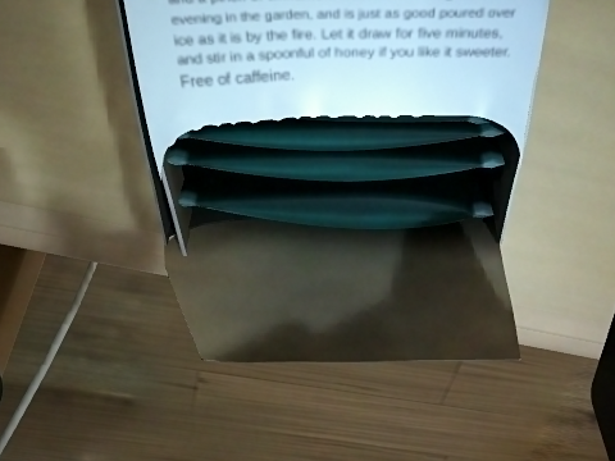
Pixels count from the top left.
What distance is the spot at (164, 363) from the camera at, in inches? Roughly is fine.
About 56 inches.

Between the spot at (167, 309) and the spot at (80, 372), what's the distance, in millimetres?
It's about 242 millimetres.

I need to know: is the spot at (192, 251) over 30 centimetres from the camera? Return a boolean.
false

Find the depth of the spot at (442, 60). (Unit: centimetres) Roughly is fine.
Looks like 13 centimetres.

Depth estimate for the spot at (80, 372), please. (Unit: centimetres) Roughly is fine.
Somewhere near 145 centimetres.

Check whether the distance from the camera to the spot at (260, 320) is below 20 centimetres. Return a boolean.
true

